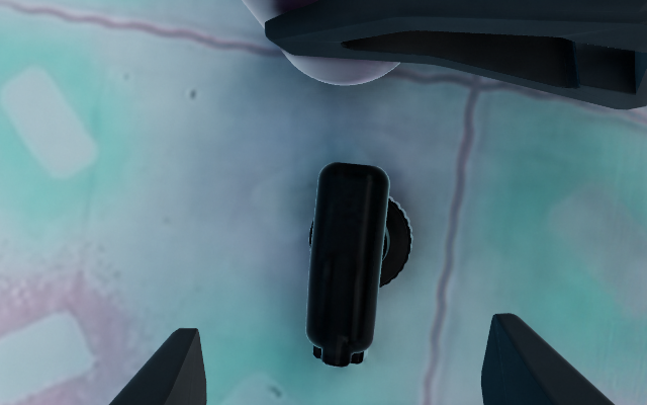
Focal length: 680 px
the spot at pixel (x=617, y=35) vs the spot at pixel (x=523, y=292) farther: spot at pixel (x=523, y=292)
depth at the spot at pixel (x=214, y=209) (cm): 21
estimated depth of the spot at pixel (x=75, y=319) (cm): 22
